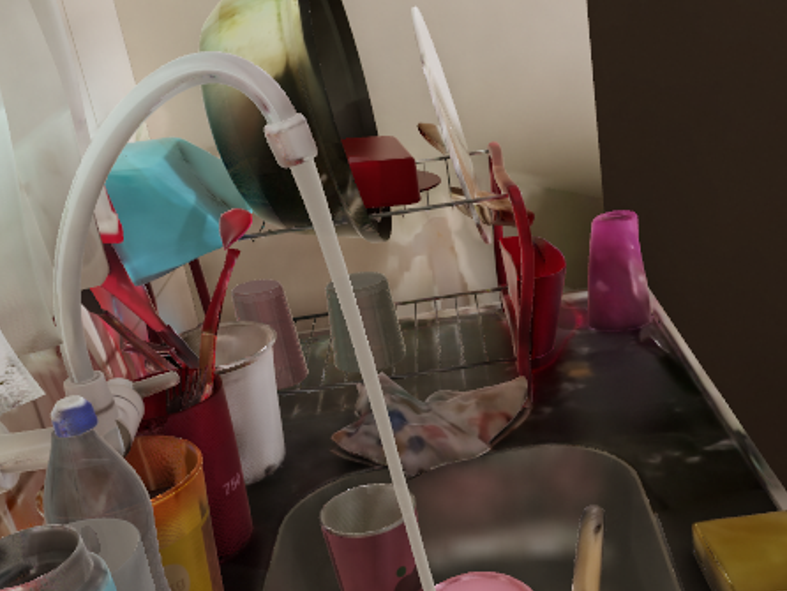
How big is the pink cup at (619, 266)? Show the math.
Physical span ≈ 13.7 cm
Edge pixels: (619, 210), (619, 331)
Apparent span = 331 - 210 = 121 px
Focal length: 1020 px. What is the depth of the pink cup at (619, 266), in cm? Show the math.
Distance from the camera = focal length × physical span / apparent span = 1020 × 13.7 / 121 = 115.5 cm
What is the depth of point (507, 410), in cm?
95.7
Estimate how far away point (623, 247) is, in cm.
113.8
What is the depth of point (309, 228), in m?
0.943
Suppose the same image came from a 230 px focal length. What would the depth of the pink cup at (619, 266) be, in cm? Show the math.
Distance from the camera = focal length × physical span / apparent span = 230 × 13.7 / 121 = 26.0 cm
